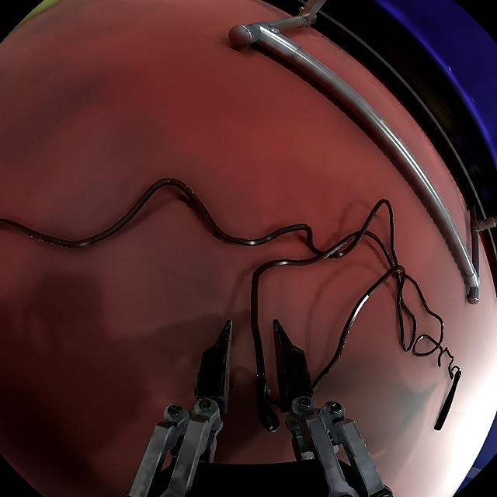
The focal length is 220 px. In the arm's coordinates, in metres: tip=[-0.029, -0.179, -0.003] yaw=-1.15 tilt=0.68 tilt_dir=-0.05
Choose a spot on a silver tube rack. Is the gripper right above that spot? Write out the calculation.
Silver tube rack: at (269, 29)
Going straight down, the gripper lands at: (244, 318)
Offset right in the picture ≈ 0.018 m
Offset up in the picture ≈ 0.326 m
Picture right, in the arm's axes = (cos(yaw), sin(yaw)) = (cos(-1.15), sin(-1.15)) = (0.408, -0.913)
Picture up, in the arm's axes = (-sin(yaw), cos(yaw)) = (0.913, 0.408)
Move = offset right × picture right + offset up × picture up = 0.018 × (0.408, -0.913) + 0.326 × (0.913, 0.408) = (0.305, 0.117) m
Goal = tip + move = (-0.029, -0.179) + (0.305, 0.117) = (0.276, -0.062) m
Distance to move = √(0.305² + 0.117²) = 0.327 m
Lined up (within 0.02 m)? 0.327 ≥ 0.02, so no
